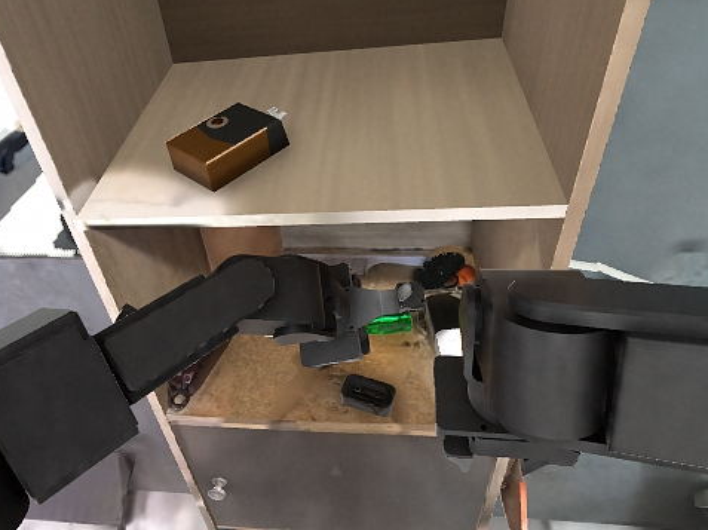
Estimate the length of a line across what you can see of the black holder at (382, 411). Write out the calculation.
True size ≈ 6.2 cm
Opposite edges: (341, 387), (394, 403)
Size in the image = √((394 − 341)² + (403 − 387)²) = 55 px
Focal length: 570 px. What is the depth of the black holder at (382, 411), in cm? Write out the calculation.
Depth = focal length × true size ÷ size in the image = 570 × 6.2 ÷ 55 = 64.3 cm
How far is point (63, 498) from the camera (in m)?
1.271
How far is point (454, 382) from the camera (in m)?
0.414
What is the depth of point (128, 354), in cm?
39.9
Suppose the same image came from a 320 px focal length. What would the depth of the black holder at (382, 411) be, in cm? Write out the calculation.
Depth = focal length × true size ÷ size in the image = 320 × 6.2 ÷ 55 = 36.1 cm
